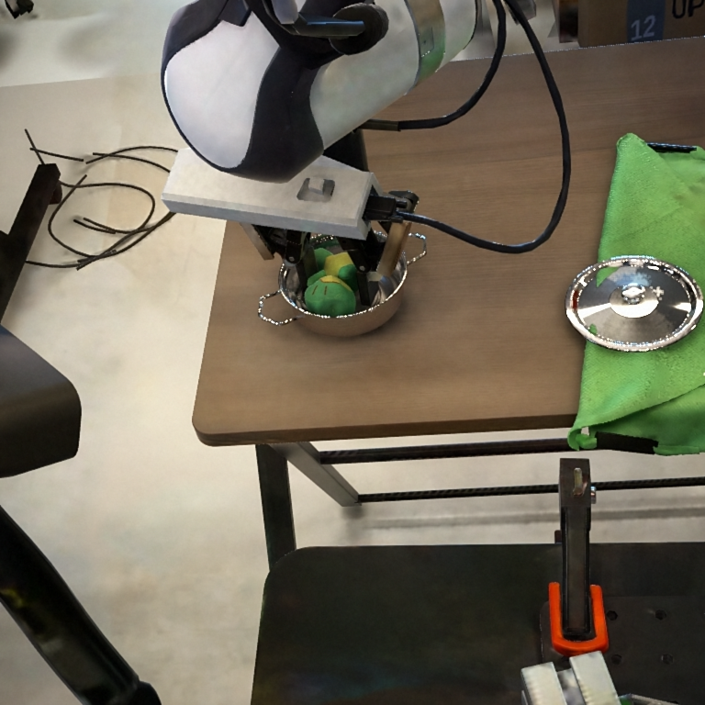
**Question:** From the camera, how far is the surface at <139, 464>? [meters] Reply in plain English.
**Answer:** Somewhere near 1.68 meters.

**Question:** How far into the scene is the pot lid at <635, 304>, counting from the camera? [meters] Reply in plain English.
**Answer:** Somewhere near 0.79 meters.

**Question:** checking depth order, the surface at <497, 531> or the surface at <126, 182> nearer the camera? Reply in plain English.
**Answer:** The surface at <497, 531> is closer to the camera.

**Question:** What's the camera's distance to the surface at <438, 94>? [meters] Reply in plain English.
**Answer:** I'd estimate 1.02 meters.

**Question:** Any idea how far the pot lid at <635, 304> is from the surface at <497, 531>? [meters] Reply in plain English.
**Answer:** Around 0.78 meters, point to point.

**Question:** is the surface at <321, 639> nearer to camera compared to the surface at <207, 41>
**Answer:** no

